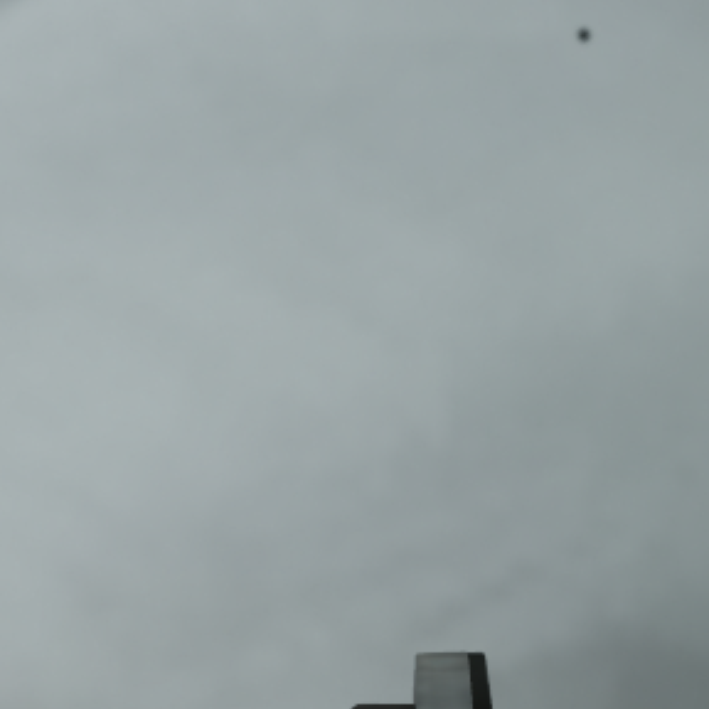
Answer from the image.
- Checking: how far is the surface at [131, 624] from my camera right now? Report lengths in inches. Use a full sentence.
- In this image, the depth of the surface at [131, 624] is roughly 11.9 inches.
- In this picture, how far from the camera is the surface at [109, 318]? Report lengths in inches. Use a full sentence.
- The estimated depth of the surface at [109, 318] from the camera is 11.4 inches.
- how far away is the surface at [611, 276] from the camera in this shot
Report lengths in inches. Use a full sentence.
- Looking through the camera, the surface at [611, 276] is about 11.3 inches away.
